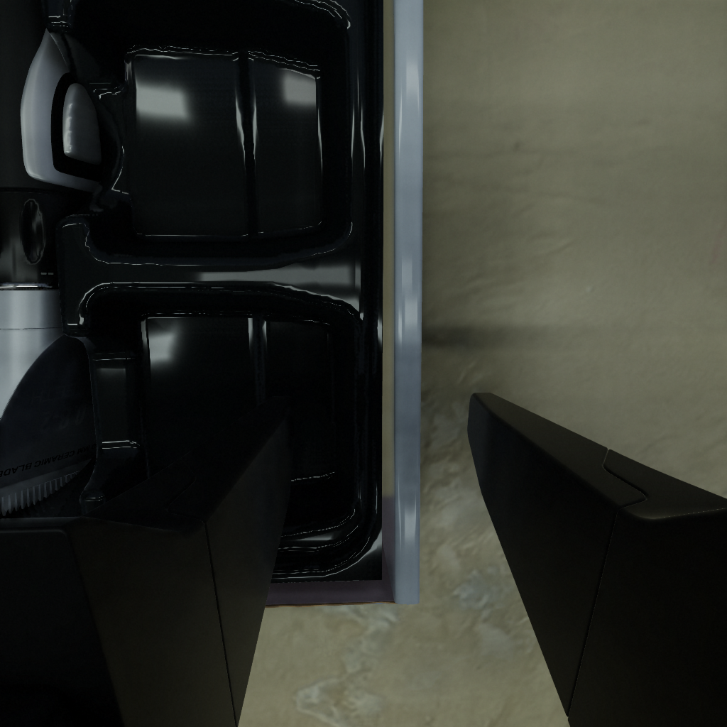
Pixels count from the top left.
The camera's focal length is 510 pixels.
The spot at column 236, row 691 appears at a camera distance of 7.1 cm.
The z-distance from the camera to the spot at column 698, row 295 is 16.8 cm.
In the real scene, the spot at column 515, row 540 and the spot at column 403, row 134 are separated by 7.8 cm, point to point.
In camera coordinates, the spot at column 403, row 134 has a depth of 10.0 cm.
